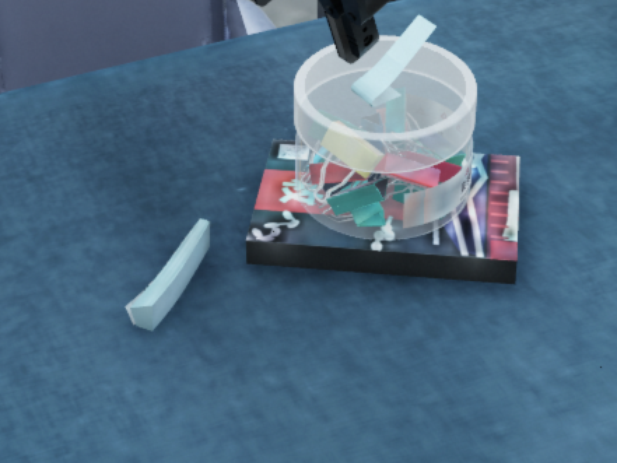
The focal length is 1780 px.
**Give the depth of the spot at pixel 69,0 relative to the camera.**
129.3 cm

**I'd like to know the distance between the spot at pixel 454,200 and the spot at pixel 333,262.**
7.4 cm

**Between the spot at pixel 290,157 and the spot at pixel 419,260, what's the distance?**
11.3 cm

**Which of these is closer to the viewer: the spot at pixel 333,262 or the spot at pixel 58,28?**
The spot at pixel 333,262

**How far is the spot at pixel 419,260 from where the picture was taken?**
97.3 cm

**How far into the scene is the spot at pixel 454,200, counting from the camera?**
98.1 cm

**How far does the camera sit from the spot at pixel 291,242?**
97.8 cm

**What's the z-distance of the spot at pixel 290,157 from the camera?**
104.0 cm

